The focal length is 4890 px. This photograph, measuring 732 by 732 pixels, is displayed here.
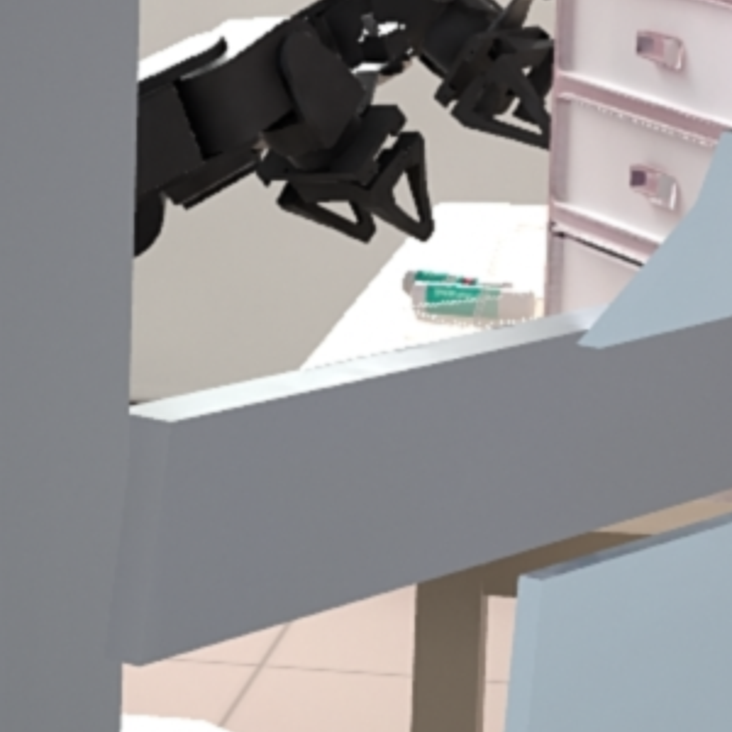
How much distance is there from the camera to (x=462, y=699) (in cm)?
335.0

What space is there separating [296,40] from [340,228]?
0.595ft

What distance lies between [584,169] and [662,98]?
5.60 inches

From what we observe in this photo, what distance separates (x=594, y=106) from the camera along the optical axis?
3520 mm

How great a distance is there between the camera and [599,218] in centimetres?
352.6

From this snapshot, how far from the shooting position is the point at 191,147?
3.300 meters

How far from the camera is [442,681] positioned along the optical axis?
131.87 inches

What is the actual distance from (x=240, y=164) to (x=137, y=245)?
116 millimetres

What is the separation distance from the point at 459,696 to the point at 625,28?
1.649ft

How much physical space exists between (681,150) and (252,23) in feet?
1.037

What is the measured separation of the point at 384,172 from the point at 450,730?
0.388 metres

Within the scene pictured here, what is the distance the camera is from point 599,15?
3.528 m

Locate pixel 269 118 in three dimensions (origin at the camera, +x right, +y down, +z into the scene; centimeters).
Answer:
(-6.6, -16.9, 332.7)

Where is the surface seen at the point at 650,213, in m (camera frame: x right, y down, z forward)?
(0.201, -0.108, 3.465)

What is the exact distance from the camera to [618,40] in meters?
3.500

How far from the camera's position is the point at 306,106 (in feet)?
10.957

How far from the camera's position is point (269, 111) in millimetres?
3327

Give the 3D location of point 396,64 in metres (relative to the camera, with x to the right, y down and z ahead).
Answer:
(0.022, -0.213, 3.449)
